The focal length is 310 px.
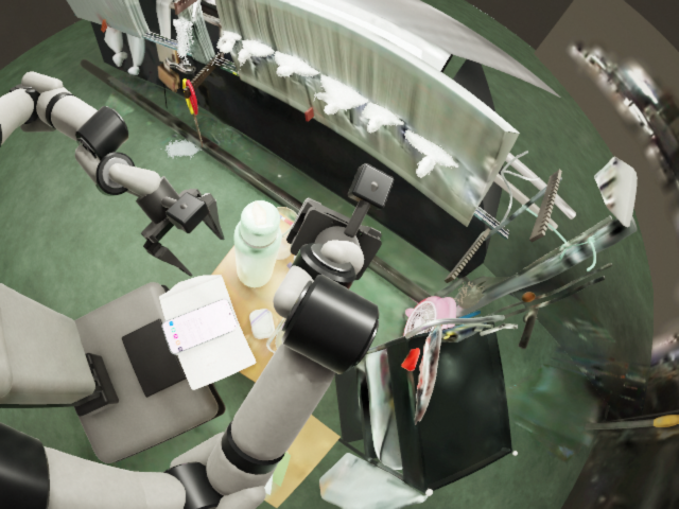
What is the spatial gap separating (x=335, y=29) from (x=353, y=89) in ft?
0.44

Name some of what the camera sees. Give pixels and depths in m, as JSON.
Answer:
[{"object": "black floor rail", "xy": [148, 105], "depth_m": 1.257}, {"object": "white cloth", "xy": [345, 485], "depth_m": 0.666}, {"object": "white earbud case", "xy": [258, 319], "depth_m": 0.609}, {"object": "white notebook", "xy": [228, 347], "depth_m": 0.577}]

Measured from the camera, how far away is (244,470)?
0.23 meters

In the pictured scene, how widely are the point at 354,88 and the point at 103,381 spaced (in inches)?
39.08

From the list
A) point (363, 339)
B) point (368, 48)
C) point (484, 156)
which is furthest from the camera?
point (484, 156)

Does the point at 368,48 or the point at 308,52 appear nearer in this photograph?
the point at 368,48

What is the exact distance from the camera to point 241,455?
0.23 meters

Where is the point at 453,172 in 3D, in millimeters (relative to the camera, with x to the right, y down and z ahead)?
(237, -171, 589)

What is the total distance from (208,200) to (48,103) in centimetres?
35.1

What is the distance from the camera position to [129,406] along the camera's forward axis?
0.67 meters

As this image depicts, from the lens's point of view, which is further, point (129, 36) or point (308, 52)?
point (129, 36)

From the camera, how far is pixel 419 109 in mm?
522

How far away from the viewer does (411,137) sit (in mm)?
561

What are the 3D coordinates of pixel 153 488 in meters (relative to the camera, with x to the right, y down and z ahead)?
(-0.187, 0.235, 0.202)

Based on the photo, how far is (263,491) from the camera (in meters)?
0.24

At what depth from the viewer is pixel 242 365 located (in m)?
0.57

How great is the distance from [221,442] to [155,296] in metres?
0.74

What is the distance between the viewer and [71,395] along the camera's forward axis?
347 mm
